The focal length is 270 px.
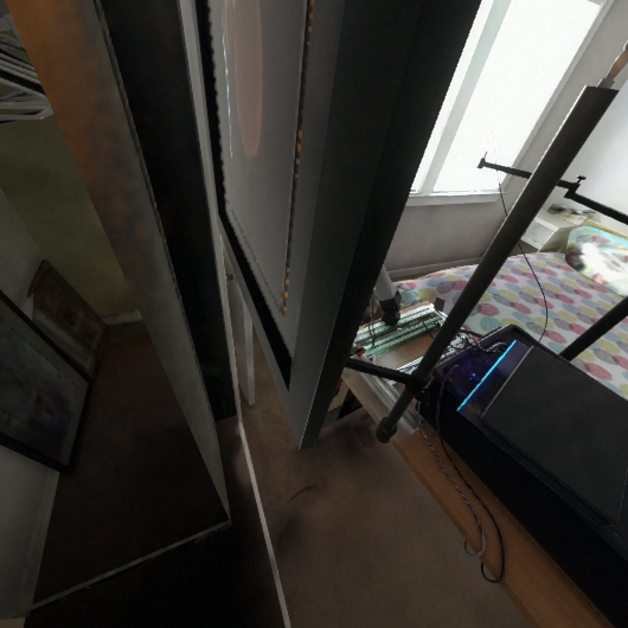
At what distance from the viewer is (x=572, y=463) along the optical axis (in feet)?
1.699

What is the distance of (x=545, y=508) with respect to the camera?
55.8 centimetres

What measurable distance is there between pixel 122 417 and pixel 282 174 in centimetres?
175.2

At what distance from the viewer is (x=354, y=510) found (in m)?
1.275

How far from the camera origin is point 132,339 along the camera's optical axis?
182.6 centimetres

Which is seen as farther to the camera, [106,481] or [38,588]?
[106,481]

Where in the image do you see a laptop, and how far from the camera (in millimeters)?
(583, 414), 610 millimeters

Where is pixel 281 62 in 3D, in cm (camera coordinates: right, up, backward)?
(-2.0, 15.0, -16.4)

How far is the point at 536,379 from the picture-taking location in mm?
668

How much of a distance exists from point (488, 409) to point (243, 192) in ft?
2.080

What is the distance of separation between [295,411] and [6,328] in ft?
4.899

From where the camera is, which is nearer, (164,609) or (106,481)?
(164,609)

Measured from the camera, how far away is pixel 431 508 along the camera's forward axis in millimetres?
1325

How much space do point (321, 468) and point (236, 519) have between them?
45.7 centimetres

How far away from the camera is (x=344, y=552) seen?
45.38 inches

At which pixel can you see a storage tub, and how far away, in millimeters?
(561, 529), 543 millimeters

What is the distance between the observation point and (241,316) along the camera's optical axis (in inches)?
44.44

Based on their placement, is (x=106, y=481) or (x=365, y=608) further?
(x=106, y=481)

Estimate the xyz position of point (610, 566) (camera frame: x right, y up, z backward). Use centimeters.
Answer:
(53.2, -45.7, -48.7)
